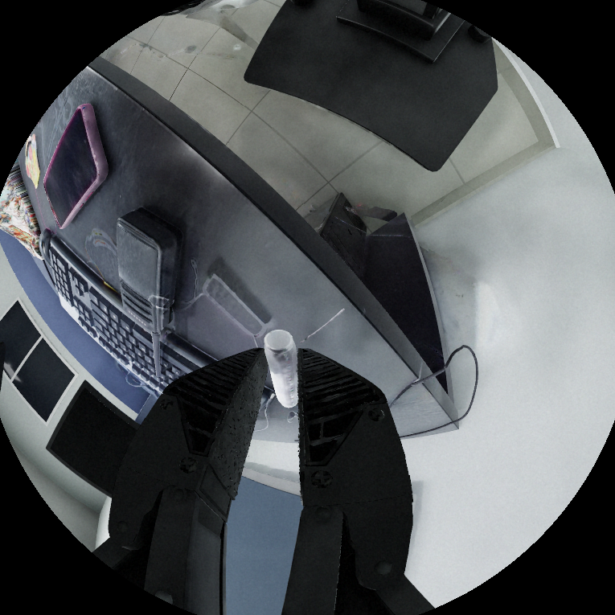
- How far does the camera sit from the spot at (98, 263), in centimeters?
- Depth: 19.8 cm.
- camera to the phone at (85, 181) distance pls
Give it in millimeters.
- 103 mm.
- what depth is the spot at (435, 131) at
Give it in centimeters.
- It's 36.0 cm away.
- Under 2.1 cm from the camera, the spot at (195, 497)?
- no
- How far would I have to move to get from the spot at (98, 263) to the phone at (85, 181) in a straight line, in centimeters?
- roughly 13.5 cm
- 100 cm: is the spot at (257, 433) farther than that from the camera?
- no
